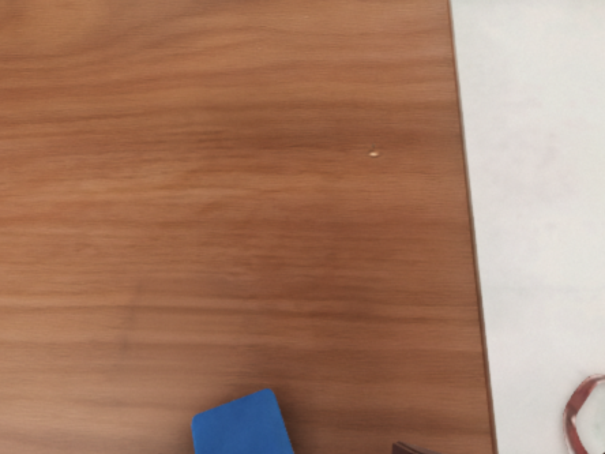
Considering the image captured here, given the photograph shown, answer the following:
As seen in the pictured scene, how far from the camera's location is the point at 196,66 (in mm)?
201

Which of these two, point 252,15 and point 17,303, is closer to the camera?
point 17,303

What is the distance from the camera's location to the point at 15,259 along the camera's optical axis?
0.180 metres

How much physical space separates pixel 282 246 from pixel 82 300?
0.074 metres

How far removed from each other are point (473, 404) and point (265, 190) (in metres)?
0.101

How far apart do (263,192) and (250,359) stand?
0.059 metres

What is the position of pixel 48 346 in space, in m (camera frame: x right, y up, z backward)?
(-0.089, -0.042, -0.176)

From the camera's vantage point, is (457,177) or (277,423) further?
(457,177)

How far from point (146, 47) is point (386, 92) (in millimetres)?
97

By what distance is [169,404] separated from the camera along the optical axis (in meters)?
0.177

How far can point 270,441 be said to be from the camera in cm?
16.4

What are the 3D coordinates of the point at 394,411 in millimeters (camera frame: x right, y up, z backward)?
(30, -61, -184)

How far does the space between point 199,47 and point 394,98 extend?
0.080m

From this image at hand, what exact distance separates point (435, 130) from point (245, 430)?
127mm

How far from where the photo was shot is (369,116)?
0.668 ft

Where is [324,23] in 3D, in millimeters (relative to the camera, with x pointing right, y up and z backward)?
(9, 82, -210)

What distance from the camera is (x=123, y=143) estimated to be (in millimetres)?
192

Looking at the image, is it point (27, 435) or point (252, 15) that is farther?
point (252, 15)

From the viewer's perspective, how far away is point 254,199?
19.3 centimetres

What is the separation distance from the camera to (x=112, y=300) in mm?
181

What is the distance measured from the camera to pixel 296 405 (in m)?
0.181
